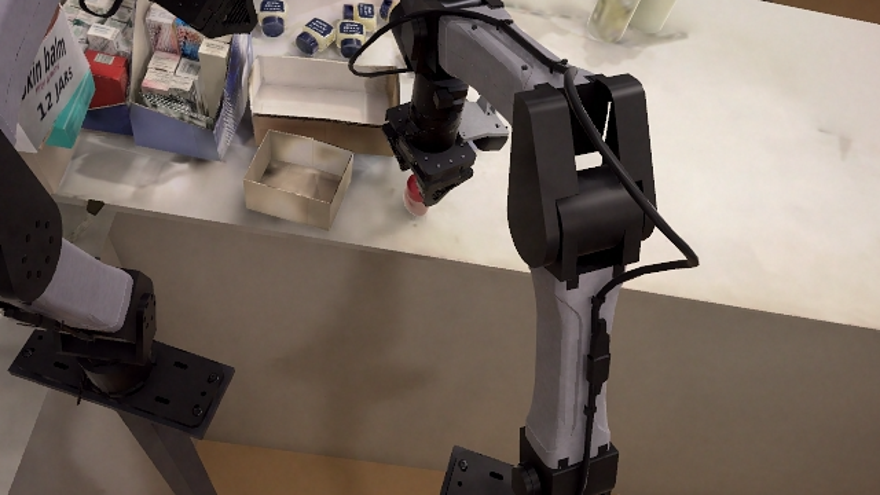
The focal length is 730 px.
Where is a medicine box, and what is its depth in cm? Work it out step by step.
Pixel: (160, 40)
Edge pixels: (159, 9), (166, 51)
Size in pixels = sqrt((166 - 159)^2 + (51 - 9)^2) = 43 px
Physical size: about 5.2 cm
Distance = focal length * physical size / size in pixels = 730 * 5.2 / 43 = 88.3 cm
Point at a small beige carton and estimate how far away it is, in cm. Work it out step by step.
Pixel: (286, 176)
Edge pixels: (250, 165), (346, 192)
Size in pixels = sqrt((346 - 250)^2 + (192 - 165)^2) = 100 px
Physical size: about 12.0 cm
Distance = focal length * physical size / size in pixels = 730 * 12.0 / 100 = 87.6 cm
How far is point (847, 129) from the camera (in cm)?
114.5
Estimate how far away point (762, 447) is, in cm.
160.4
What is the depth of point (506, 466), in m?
0.768
